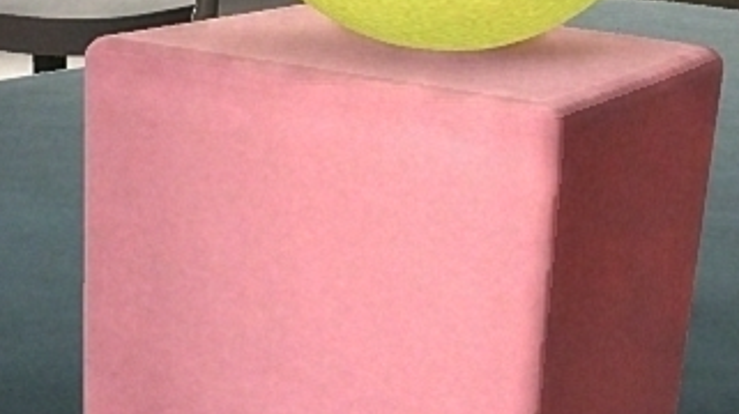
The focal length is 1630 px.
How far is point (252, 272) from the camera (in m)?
0.214
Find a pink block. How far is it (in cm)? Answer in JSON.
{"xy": [268, 389], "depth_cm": 21.7}
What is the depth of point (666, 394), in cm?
25.3
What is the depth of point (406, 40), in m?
0.223
